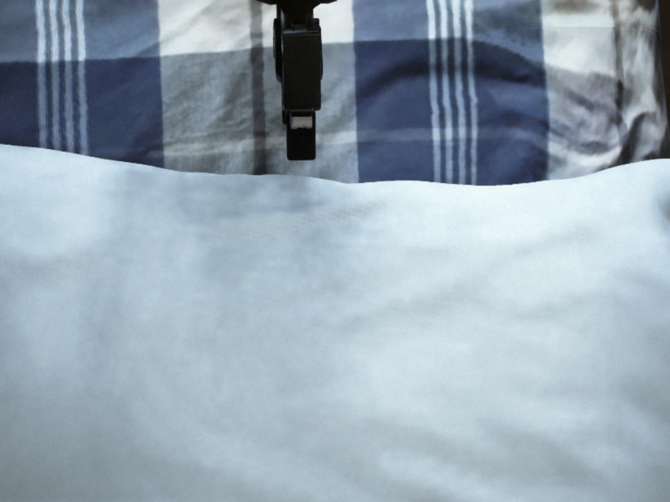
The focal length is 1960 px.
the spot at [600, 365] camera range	1.48 meters
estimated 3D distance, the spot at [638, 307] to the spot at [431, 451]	0.19 meters
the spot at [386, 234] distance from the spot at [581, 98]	0.23 meters
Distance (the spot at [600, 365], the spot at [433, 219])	0.17 meters
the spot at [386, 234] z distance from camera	1.48 meters
